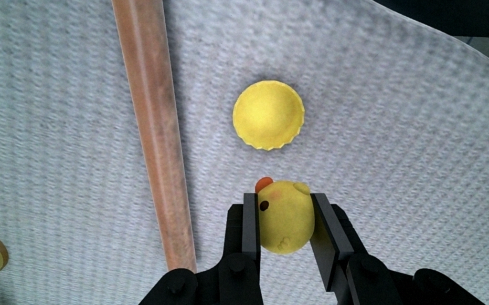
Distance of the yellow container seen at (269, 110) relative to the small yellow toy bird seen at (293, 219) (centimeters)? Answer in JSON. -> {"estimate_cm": 9.3}
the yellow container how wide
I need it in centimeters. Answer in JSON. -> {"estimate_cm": 4.7}
